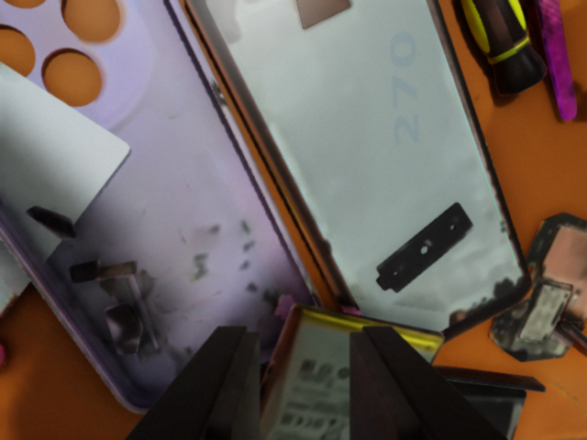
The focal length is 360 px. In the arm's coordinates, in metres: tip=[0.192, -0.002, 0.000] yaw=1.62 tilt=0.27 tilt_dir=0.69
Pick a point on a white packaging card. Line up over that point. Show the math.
White packaging card: pixel (47, 132)
Going straight down, the gripper lands at: (272, 276)
Gap right in the image ≈ -0.075 m
Gap up in the image ≈ 0.057 m
Image right, in the arm's axes = (cos(yaw), sin(yaw)) = (cos(1.62), sin(1.62)) = (-0.049, 0.999)
Image up, in the arm's axes = (-sin(yaw), cos(yaw)) = (-0.999, -0.049)
Move = gap right * image right + gap up * image up = -0.075 * (-0.049, 0.999) + 0.057 * (-0.999, -0.049) = (-0.053, -0.078) m
New position = tip + move = (0.192, -0.002) + (-0.053, -0.078) = (0.139, -0.080) m
Length of the move = sqrt((-0.053)^2 + (-0.078)^2) = 0.094 m
Lined up to begin with (within 0.02 m)? 0.094 >= 0.02, so no
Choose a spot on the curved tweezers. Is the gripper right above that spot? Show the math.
Curved tweezers: pixel (555, 46)
Going straight down, the gripper lands at: (272, 276)
Gap right in the image ≈ 0.114 m
Gap up in the image ≈ 0.091 m
Image right, in the arm's axes = (cos(yaw), sin(yaw)) = (cos(1.62), sin(1.62)) = (-0.049, 0.999)
Image up, in the arm's axes = (-sin(yaw), cos(yaw)) = (-0.999, -0.049)
Move = gap right * image right + gap up * image up = 0.114 * (-0.049, 0.999) + 0.091 * (-0.999, -0.049) = (-0.096, 0.109) m
New position = tip + move = (0.192, -0.002) + (-0.096, 0.109) = (0.096, 0.107) m
Length of the move = sqrt((-0.096)^2 + 0.109^2) = 0.145 m
Lined up (within 0.02 m)? 0.145 >= 0.02, so no
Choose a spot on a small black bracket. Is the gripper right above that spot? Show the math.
Small black bracket: pixel (431, 236)
Going straight down, the gripper lands at: (272, 276)
Gap right in the image ≈ 0.065 m
Gap up in the image ≈ 0.016 m
Image right, in the arm's axes = (cos(yaw), sin(yaw)) = (cos(1.62), sin(1.62)) = (-0.049, 0.999)
Image up, in the arm's axes = (-sin(yaw), cos(yaw)) = (-0.999, -0.049)
Move = gap right * image right + gap up * image up = 0.065 * (-0.049, 0.999) + 0.016 * (-0.999, -0.049) = (-0.019, 0.064) m
New position = tip + move = (0.192, -0.002) + (-0.019, 0.064) = (0.173, 0.062) m
Length of the move = sqrt((-0.019)^2 + 0.064^2) = 0.067 m
Lined up (within 0.02 m)? 0.067 >= 0.02, so no
